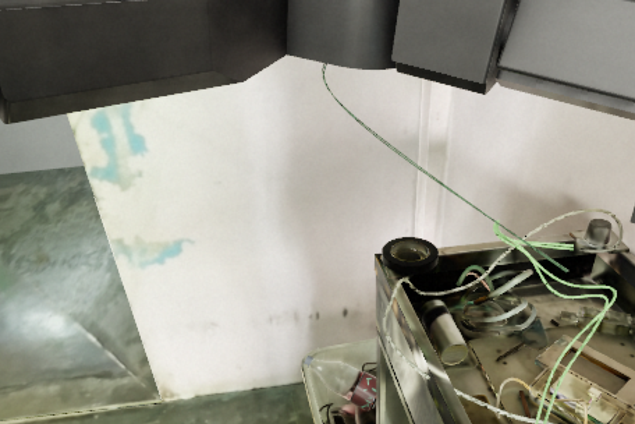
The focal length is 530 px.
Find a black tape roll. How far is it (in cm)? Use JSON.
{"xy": [407, 268], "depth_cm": 66.2}
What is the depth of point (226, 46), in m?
0.35
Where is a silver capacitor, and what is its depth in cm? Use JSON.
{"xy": [451, 339], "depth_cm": 65.0}
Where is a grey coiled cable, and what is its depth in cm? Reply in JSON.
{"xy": [474, 311], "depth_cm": 72.3}
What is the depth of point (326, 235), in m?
1.53
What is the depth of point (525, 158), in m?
0.99
